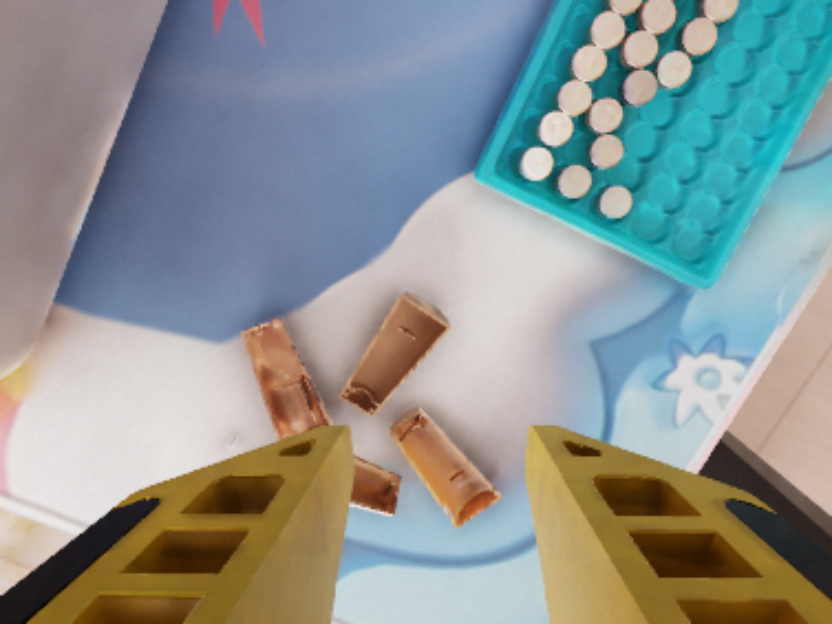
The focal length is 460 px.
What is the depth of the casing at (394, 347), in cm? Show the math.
Physical span ≈ 5.0 cm
Edge pixels: (347, 403), (432, 304)
Apparent span = √((432 − 347)² + (403 − 304)²) = 130 px
Depth = focal length × physical span / apparent span = 460 × 5.0 / 130 = 17.7 cm
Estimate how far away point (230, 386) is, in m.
0.178
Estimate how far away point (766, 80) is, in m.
0.157
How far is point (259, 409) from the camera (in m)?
0.180
